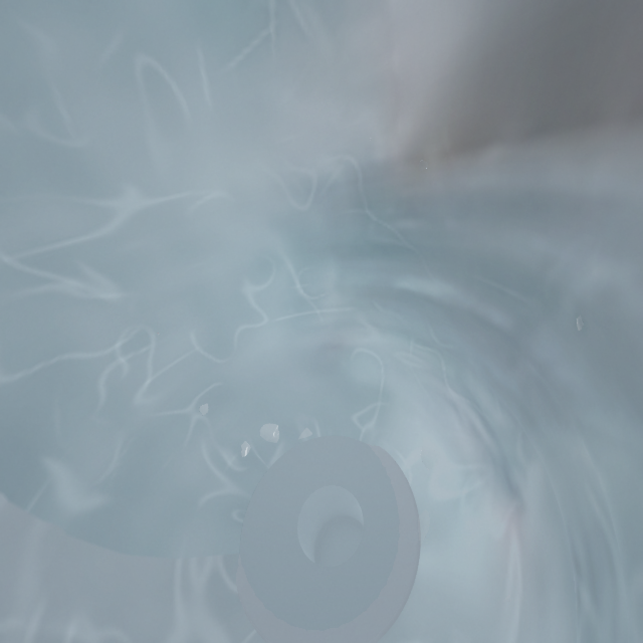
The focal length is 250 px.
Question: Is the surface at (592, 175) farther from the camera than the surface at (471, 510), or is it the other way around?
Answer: The surface at (471, 510).

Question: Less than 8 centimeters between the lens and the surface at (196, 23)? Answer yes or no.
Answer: No.

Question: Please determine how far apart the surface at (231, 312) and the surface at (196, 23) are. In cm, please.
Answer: 18.7 centimeters.

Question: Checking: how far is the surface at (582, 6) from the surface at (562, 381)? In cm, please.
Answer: 10.7 centimeters.

